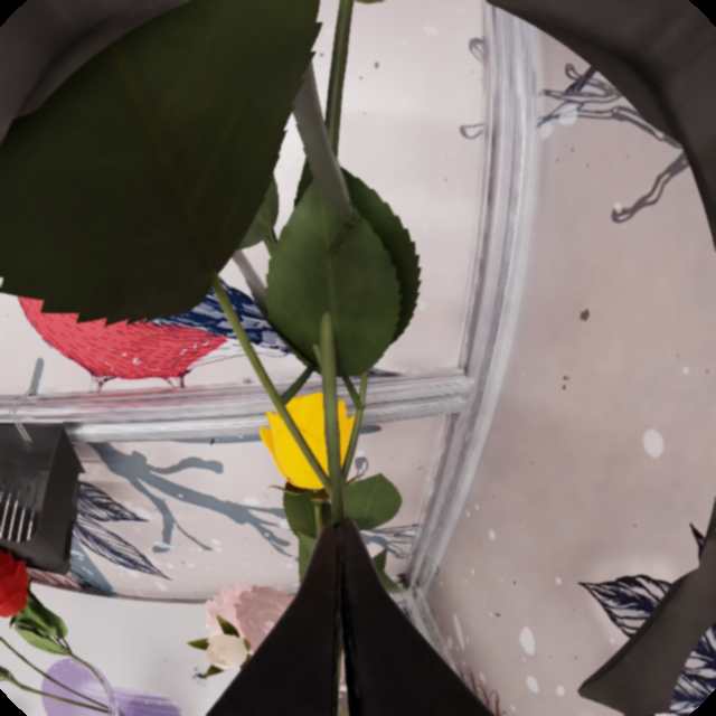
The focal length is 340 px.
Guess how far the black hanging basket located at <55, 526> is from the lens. It's roughly 16.8 cm from the lens.
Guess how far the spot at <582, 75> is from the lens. It's roughly 14.2 cm from the lens.
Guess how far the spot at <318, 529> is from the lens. It's roughly 19.3 cm from the lens.
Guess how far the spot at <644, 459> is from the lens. It's roughly 14.2 cm from the lens.
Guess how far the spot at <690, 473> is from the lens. It's roughly 10.8 cm from the lens.
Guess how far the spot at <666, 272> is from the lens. It's roughly 12.5 cm from the lens.
